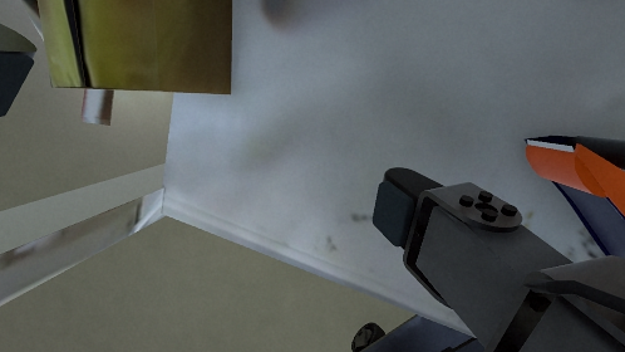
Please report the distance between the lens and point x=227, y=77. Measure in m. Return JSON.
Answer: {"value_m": 0.276}
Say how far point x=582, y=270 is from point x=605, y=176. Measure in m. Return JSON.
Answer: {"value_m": 0.169}
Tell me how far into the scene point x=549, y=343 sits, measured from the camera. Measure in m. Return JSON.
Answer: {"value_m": 0.070}
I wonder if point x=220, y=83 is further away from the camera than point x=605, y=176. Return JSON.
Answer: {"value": true}
